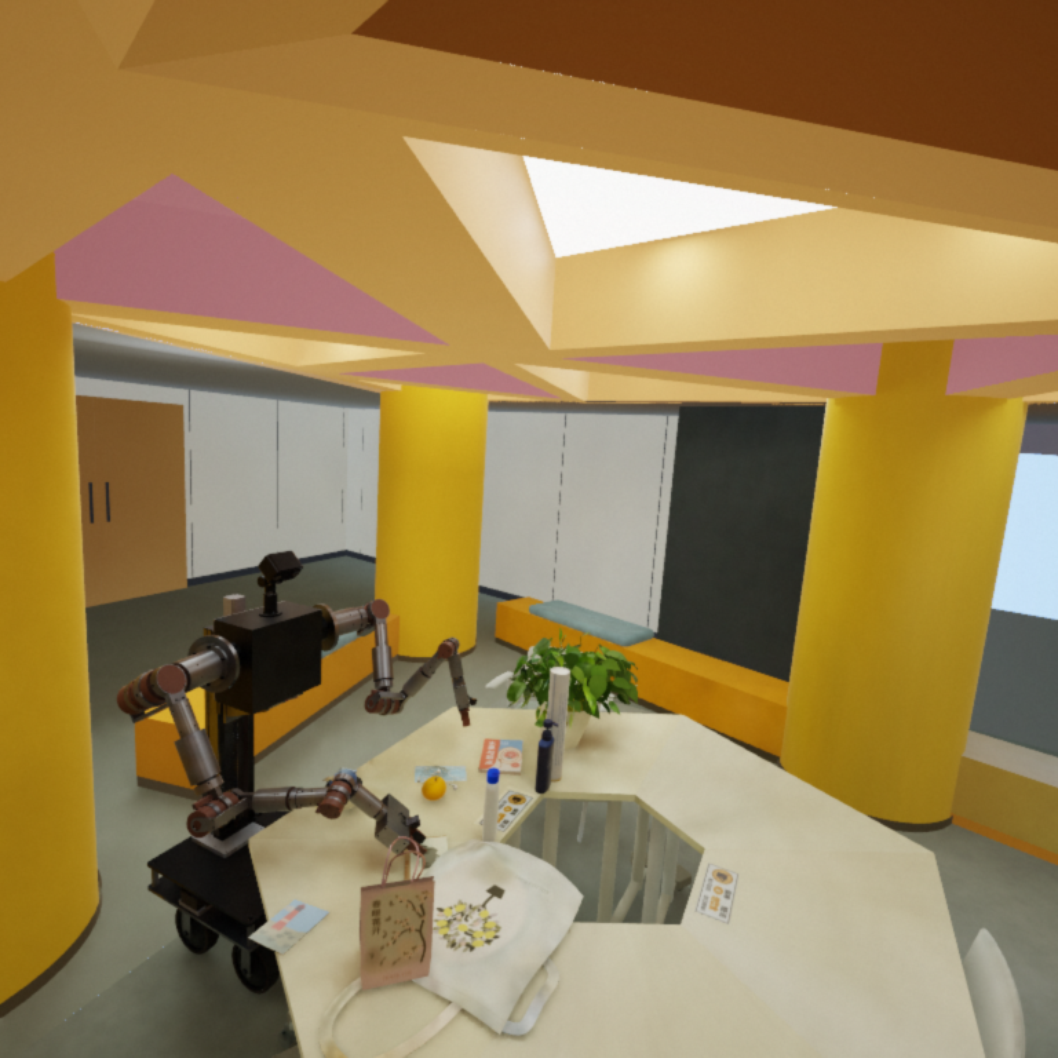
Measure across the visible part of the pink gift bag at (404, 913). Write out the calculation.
Real span ≈ 15.4 cm
Edge pixels: (359, 912), (432, 915)
Span in pixels = √((432 - 359)² + (915 - 912)²) = 73 px
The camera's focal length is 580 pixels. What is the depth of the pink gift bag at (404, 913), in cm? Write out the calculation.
Depth = focal length · real span / span in pixels = 580 · 15.4 / 73 = 122.4 cm
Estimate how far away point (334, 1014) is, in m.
1.15
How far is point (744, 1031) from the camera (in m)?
1.18
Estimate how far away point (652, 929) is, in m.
1.42
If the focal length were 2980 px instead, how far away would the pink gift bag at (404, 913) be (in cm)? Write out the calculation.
Depth = focal length · real span / span in pixels = 2980 · 15.4 / 73 = 628.7 cm
